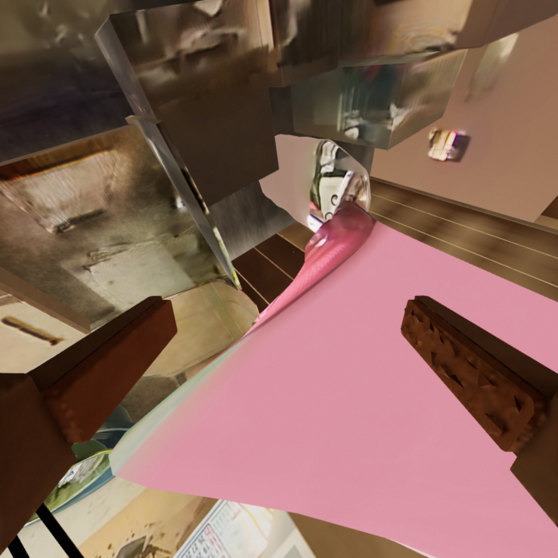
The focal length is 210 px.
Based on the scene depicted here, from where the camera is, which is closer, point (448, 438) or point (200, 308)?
point (448, 438)

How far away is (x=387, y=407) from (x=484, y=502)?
0.467 ft

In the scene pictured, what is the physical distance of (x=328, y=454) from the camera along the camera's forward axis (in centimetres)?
29.9

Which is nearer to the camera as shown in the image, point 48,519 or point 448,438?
point 48,519

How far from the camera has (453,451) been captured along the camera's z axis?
30.4 centimetres

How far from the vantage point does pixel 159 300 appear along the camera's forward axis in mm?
65

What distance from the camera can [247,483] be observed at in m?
0.279

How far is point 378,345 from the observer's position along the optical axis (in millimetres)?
408

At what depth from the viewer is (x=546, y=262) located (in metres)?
1.020

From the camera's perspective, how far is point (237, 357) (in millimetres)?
390

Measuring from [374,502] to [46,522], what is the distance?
33.8cm

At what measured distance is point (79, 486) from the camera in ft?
1.957

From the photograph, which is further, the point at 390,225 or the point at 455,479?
the point at 390,225

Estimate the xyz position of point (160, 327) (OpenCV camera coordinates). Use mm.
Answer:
(-34, 14, 60)

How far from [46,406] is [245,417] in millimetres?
345

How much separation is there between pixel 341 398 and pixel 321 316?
16.2 cm

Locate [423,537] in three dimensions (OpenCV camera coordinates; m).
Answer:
(0.183, 0.327, 0.265)
